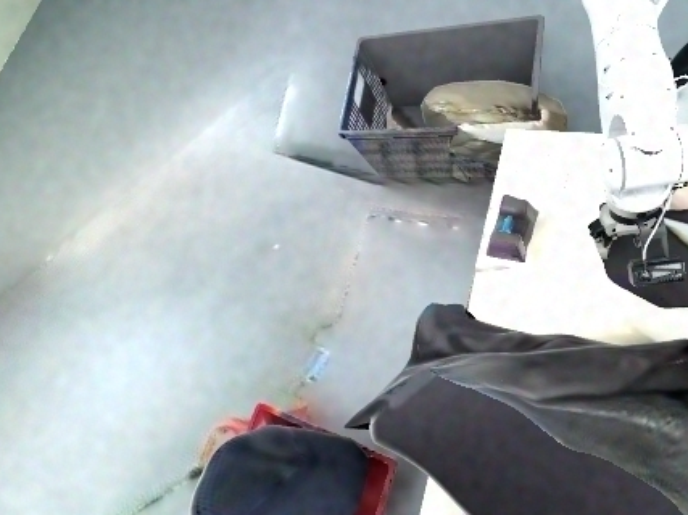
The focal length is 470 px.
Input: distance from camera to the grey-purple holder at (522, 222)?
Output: 96.0 cm
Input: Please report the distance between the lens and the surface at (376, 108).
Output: 191.5 cm
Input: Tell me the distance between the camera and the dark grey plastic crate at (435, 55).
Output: 175.6 cm
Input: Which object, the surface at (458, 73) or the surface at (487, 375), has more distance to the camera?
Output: the surface at (458, 73)
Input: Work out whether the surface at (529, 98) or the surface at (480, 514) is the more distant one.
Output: the surface at (529, 98)
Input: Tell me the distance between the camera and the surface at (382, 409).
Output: 84.3 cm
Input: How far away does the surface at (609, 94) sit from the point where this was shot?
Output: 64.8 cm
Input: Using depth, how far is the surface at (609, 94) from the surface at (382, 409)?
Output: 60.7 cm
